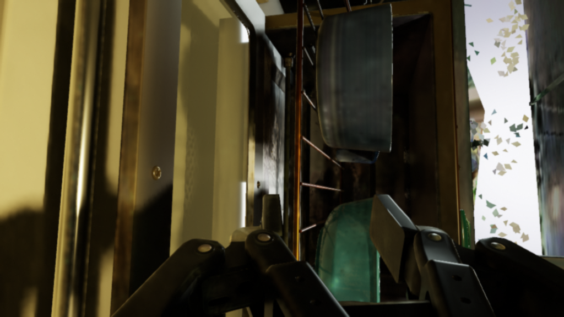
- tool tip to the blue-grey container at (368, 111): 4in
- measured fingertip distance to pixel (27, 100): 7in
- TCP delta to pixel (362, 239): 1in to the right, 2in down, 2in forward
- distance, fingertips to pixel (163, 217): 3in
